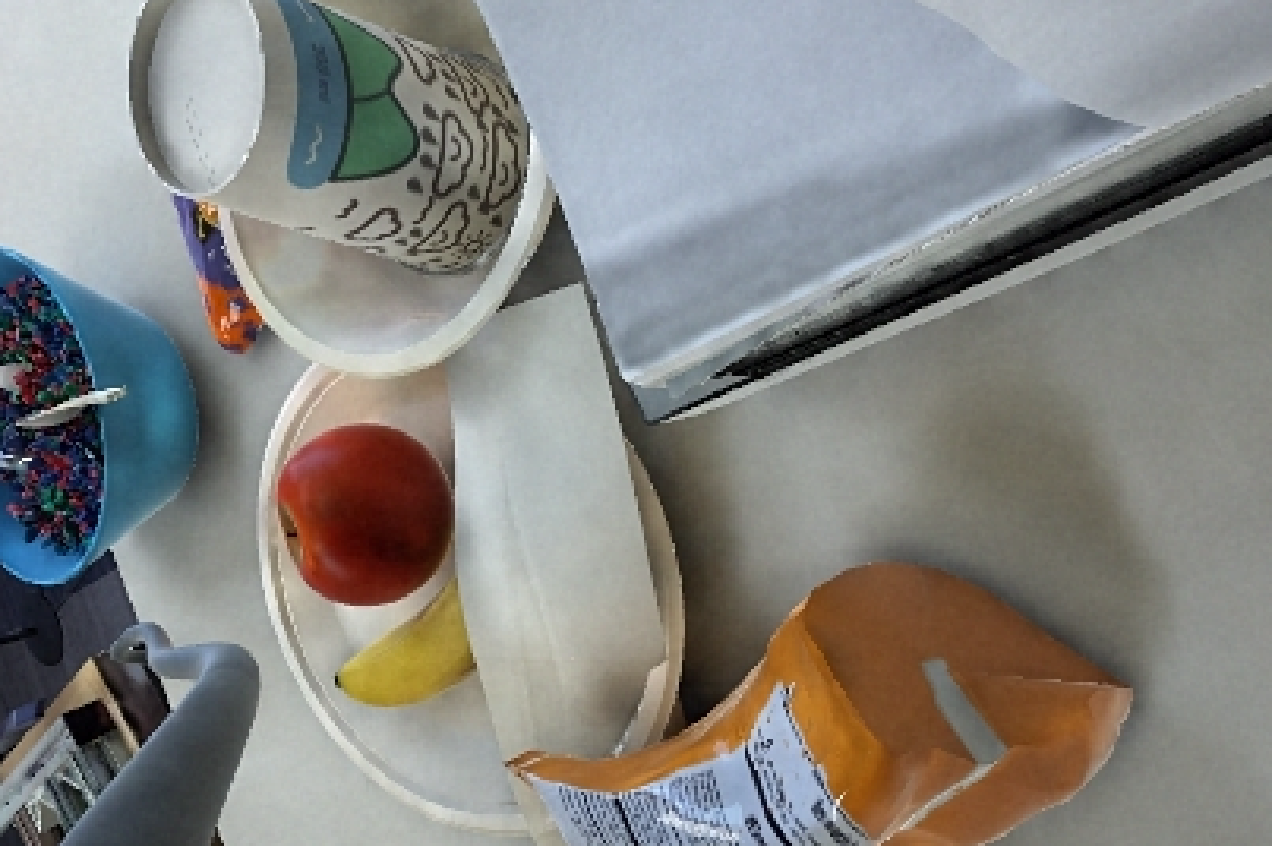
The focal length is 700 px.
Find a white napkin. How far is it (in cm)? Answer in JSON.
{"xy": [566, 692], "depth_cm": 26.6}
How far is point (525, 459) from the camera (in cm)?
25.3
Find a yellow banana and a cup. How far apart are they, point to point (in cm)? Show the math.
Yellow banana: pixel (402, 667), depth ≈ 30.1 cm
Cup: pixel (332, 162), depth ≈ 20.4 cm
Difference in the image plane ≈ 17.6 cm
Depth difference = 30.1 − 20.4 = 9.7 cm
Straight-line distance = √(difference in the image plane² + depth difference²) = √(17.6² + 9.7²) = 20.1 cm
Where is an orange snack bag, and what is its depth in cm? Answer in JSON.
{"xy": [935, 733], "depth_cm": 16.8}
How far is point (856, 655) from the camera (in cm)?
17.8
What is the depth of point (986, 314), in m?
0.210
